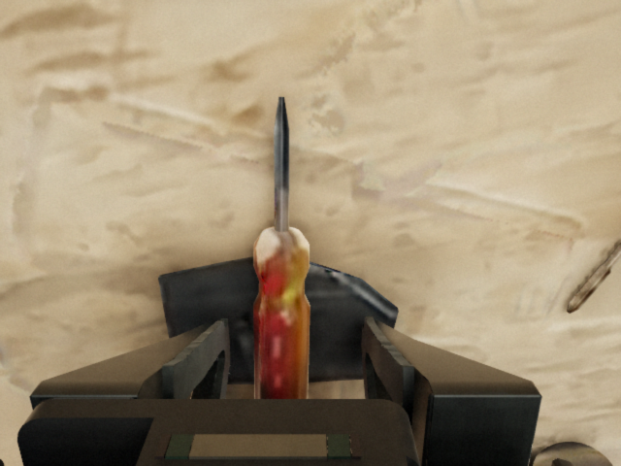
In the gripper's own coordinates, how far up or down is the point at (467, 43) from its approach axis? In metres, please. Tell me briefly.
0.092 meters up in the wrist view.
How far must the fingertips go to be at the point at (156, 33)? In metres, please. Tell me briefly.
About 0.102 meters from the point at (156, 33).
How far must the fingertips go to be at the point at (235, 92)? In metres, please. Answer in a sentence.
I estimate 0.081 meters.
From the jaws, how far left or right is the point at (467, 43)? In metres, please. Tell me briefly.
Best guess: 0.050 meters right.
